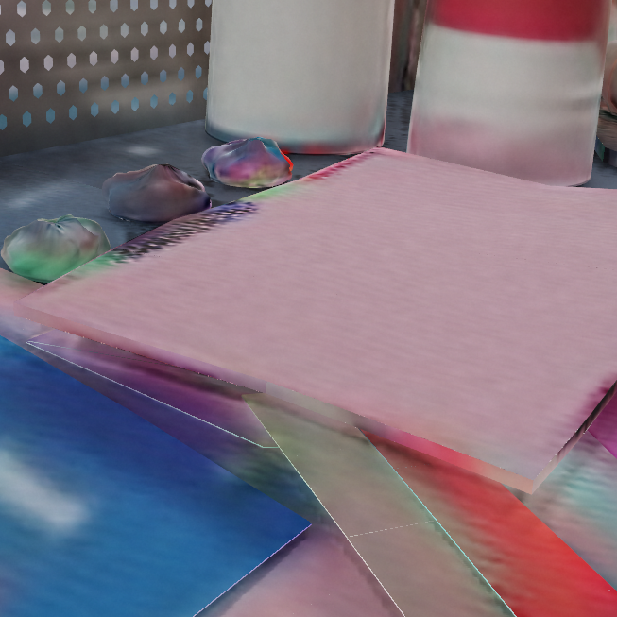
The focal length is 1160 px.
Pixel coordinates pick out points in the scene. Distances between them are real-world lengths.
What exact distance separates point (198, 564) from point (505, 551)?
0.156 feet

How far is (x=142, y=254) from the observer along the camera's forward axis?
0.932 feet

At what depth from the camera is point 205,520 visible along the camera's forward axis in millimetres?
185

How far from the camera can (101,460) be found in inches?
7.89

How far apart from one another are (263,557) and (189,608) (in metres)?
0.019

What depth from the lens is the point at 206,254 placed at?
28.9 cm

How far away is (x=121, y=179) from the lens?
358 millimetres

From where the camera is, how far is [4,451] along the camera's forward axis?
0.650 ft

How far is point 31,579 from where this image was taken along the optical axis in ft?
0.533

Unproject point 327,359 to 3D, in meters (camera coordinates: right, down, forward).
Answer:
(0.004, 0.010, 0.223)

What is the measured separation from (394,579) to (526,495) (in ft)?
0.121

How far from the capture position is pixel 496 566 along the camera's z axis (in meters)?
0.176

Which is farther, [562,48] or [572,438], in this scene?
[562,48]

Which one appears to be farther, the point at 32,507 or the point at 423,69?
the point at 423,69

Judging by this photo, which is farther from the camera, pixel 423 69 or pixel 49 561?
pixel 423 69

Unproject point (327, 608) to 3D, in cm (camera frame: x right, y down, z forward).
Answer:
(0.3, 4.4, 17.0)

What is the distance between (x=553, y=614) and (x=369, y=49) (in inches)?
12.48
